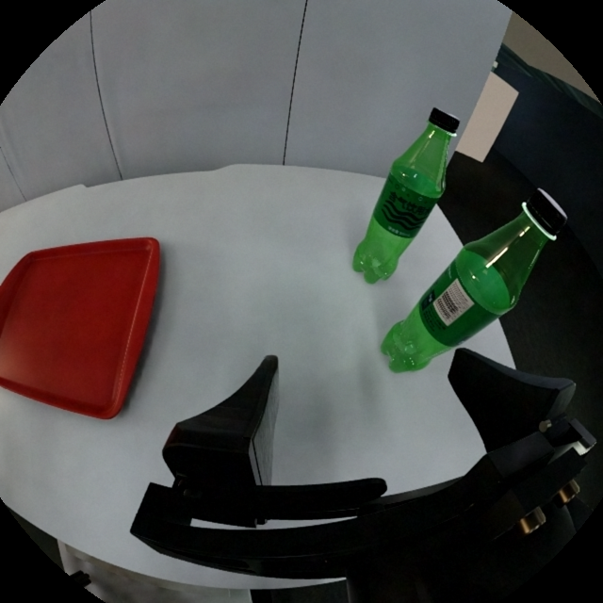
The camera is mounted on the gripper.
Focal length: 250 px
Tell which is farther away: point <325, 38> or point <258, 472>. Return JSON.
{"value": "point <325, 38>"}
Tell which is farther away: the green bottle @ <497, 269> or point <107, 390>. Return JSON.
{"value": "point <107, 390>"}
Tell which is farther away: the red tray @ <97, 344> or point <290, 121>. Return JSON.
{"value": "point <290, 121>"}
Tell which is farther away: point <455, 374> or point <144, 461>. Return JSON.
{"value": "point <144, 461>"}
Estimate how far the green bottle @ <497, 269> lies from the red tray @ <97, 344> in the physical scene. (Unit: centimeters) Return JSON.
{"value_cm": 40.6}
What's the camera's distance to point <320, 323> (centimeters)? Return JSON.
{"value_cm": 29.9}
